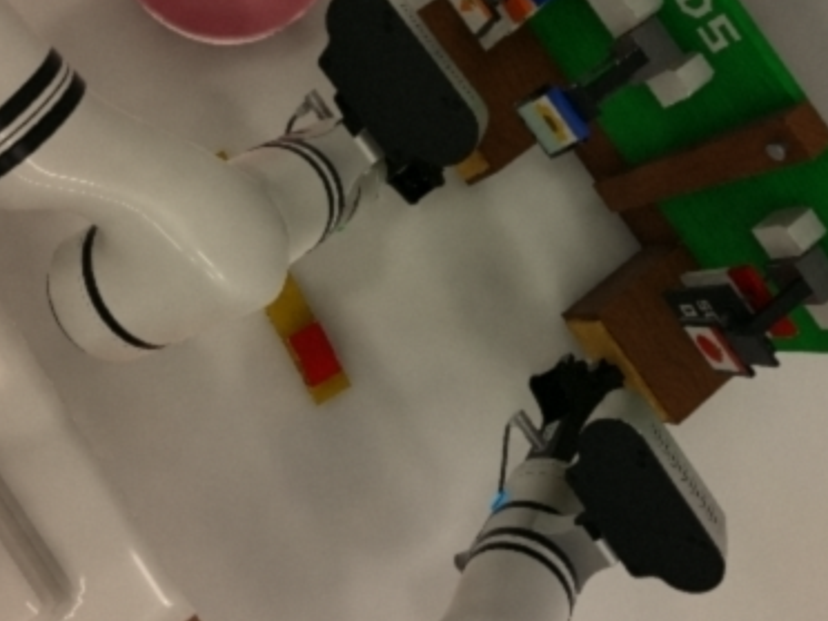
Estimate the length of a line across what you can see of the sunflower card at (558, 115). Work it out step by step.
True span: about 2.9 cm
Edge pixels: (545, 96), (576, 139)
Apparent span = sqrt((576 - 545)^2 + (139 - 96)^2) = 53 px
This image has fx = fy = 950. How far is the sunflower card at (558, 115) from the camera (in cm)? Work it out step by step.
Depth = focal length * true span / apparent span = 950 * 2.9 / 53 = 52.0 cm
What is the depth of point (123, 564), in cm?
102.2
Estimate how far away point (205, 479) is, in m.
0.643
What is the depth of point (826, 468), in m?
0.744
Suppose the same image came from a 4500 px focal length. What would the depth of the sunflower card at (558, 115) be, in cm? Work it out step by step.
Depth = focal length * true span / apparent span = 4500 * 2.9 / 53 = 246.2 cm
